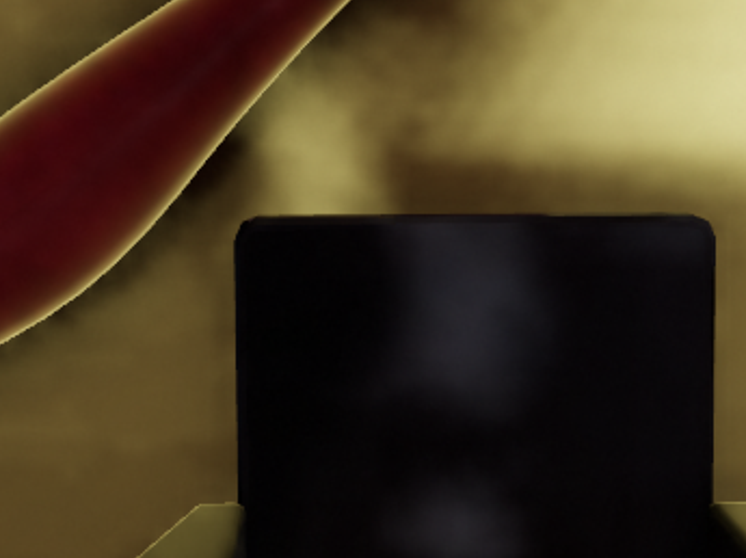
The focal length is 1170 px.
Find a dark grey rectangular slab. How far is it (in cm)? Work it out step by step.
Pixel: (411, 396)
Edge pixels: (238, 436), (713, 436)
Span in pixels = 713 - 238 = 475 px
Physical span ≈ 4.2 cm
Distance = focal length * physical span / span in pixels = 1170 * 4.2 / 475 = 10.3 cm
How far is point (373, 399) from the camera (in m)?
0.103
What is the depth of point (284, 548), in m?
0.104
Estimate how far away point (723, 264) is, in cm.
14.2
